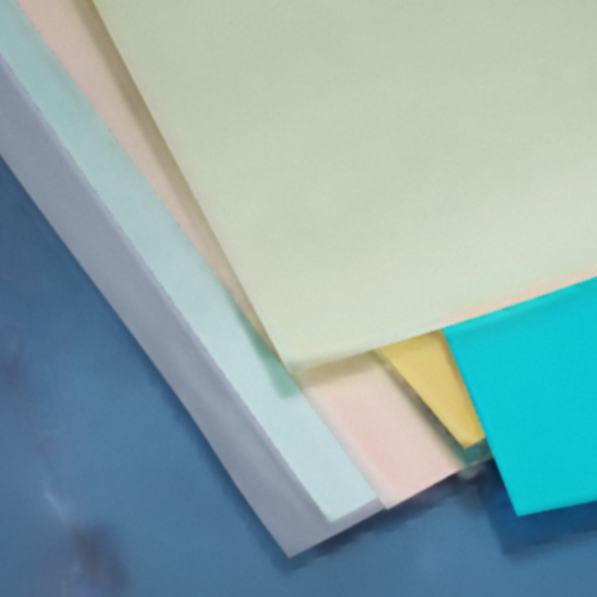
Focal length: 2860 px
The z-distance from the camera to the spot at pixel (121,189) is 0.714m.
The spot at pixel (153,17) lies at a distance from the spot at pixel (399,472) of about 0.138m.
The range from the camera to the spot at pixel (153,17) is 0.735m.
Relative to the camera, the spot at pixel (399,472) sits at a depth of 0.688m.
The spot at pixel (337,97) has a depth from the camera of 0.734m.
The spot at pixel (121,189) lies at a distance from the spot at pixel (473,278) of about 0.091m.
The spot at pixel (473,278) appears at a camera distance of 0.716m.
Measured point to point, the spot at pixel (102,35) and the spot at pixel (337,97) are 0.063m apart.
